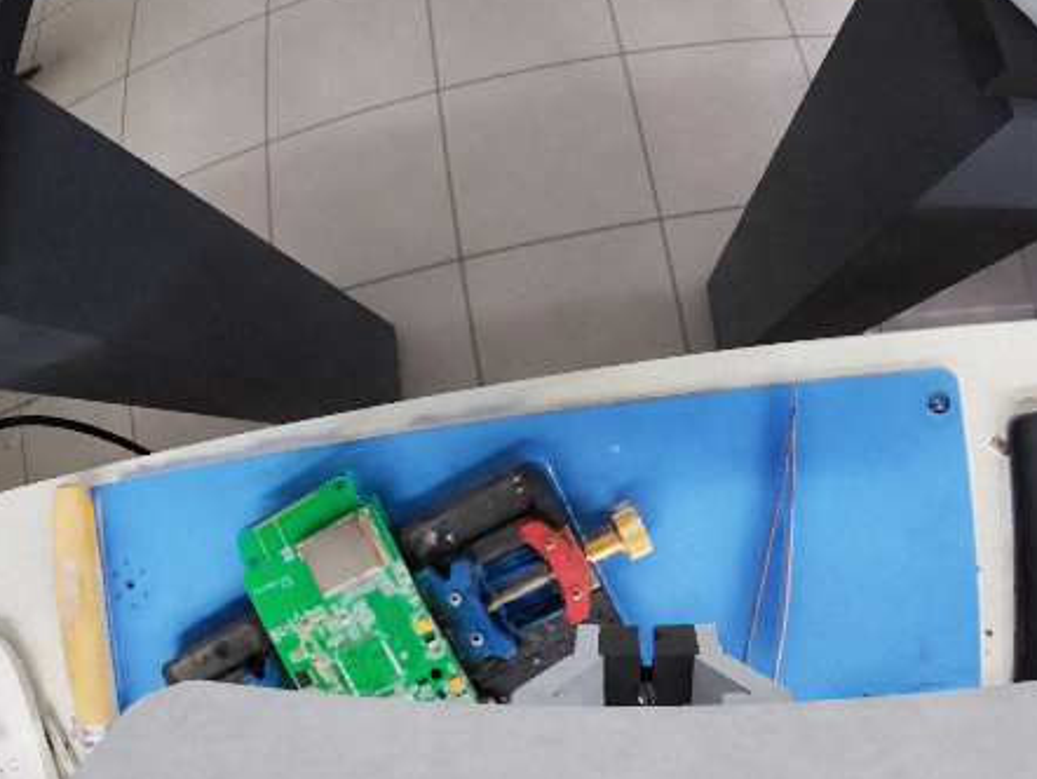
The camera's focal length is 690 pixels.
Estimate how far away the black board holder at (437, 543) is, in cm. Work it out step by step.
Actual size ≈ 7.0 cm
Edges: (436, 625), (637, 516)
Size in pixels = √((637 - 436)² + (625 - 516)²) = 229 px
Distance from the camera = focal length · actual size / size in pixels = 690 · 7.0 / 229 = 21.1 cm
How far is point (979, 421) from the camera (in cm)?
22.6
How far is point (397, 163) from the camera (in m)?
1.00
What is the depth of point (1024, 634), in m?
0.22
